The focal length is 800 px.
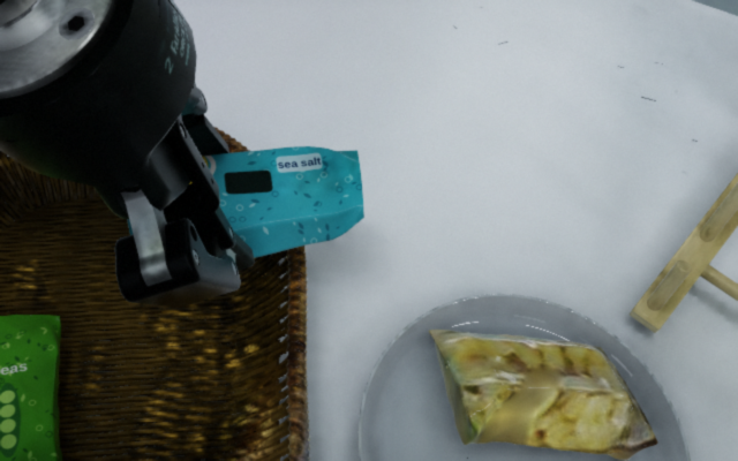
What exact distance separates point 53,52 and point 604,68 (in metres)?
0.52

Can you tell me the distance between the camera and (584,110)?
2.017ft

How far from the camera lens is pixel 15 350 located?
0.42m

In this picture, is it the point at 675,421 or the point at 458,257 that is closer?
the point at 675,421

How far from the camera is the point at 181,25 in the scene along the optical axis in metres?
0.25

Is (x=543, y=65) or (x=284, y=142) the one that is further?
(x=543, y=65)

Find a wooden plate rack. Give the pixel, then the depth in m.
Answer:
(683, 276), 0.452 m

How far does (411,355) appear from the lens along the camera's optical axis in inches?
18.26

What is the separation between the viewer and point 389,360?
1.481ft

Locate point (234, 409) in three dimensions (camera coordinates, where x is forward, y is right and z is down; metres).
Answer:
(0.434, -0.073, 0.098)

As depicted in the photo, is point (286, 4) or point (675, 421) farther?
point (286, 4)

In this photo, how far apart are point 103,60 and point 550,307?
0.33 metres

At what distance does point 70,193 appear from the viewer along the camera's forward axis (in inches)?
19.86

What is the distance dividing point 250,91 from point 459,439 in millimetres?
295

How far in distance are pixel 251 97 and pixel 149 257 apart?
1.080ft

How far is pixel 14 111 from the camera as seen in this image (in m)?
0.21

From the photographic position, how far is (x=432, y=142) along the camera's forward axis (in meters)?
0.58

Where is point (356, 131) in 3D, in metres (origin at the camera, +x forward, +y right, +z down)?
(0.573, -0.009, -0.071)
